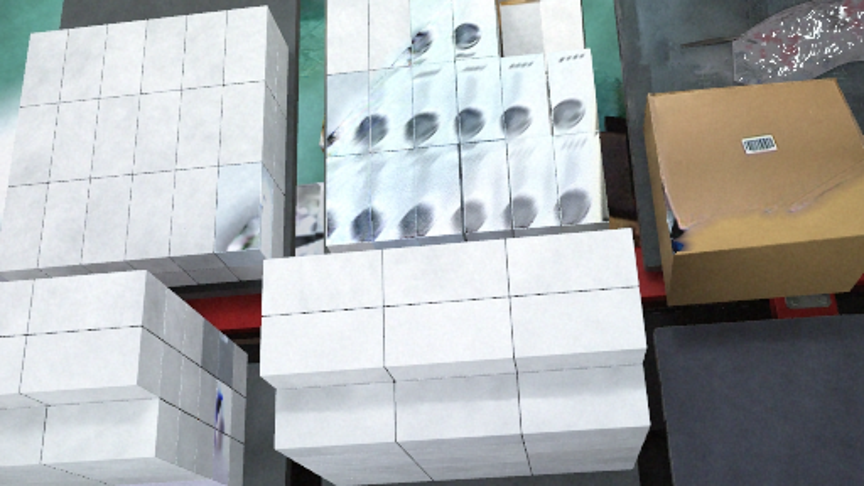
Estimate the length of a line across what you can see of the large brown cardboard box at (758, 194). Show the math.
Physical span ≈ 30.7 cm
Opposite edges: (749, 86), (767, 298)
Apparent span = sqrt((767 - 749)^2 + (298 - 86)^2) = 213 px
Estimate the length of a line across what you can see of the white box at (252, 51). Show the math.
Physical span ≈ 8.1 cm
Opposite edges: (226, 50), (276, 52)
Apparent span = sqrt((276 - 226)^2 + (52 - 50)^2) = 50 px
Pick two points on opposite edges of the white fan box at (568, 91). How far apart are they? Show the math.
Physical span ≈ 6.8 cm
Opposite edges: (548, 94), (595, 89)
Apparent span = sqrt((595 - 548)^2 + (94 - 89)^2) = 47 px
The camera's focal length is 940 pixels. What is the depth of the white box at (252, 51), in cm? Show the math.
Distance = focal length * physical span / apparent span = 940 * 8.1 / 50 = 152.3 cm
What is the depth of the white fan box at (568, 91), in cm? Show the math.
Distance = focal length * physical span / apparent span = 940 * 6.8 / 47 = 136.0 cm
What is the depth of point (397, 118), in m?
1.404
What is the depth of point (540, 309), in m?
1.002
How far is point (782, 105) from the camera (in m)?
1.325
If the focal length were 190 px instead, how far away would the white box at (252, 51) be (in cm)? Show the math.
Distance = focal length * physical span / apparent span = 190 * 8.1 / 50 = 30.8 cm
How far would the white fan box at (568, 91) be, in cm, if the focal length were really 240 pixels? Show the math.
Distance = focal length * physical span / apparent span = 240 * 6.8 / 47 = 34.7 cm
